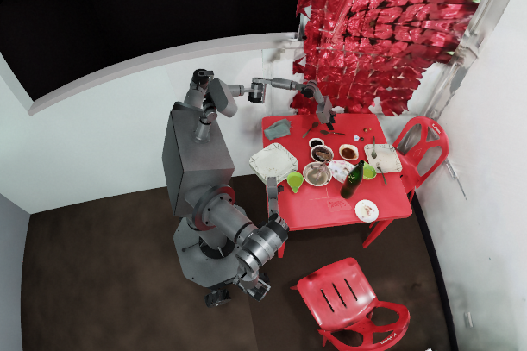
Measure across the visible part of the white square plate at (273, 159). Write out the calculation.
Physical size ≈ 20.1 cm
Edge pixels: (258, 172), (288, 151)
Size in the image = √((288 − 258)² + (172 − 151)²) = 37 px
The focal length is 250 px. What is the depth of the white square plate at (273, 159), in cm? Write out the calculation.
Depth = focal length × physical size ÷ size in the image = 250 × 20.1 ÷ 37 = 135.8 cm
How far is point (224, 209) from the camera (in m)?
0.705
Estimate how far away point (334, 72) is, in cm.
123.9
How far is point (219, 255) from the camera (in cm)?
149.4
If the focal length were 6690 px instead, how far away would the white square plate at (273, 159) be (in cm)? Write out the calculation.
Depth = focal length × physical size ÷ size in the image = 6690 × 20.1 ÷ 37 = 3634.3 cm
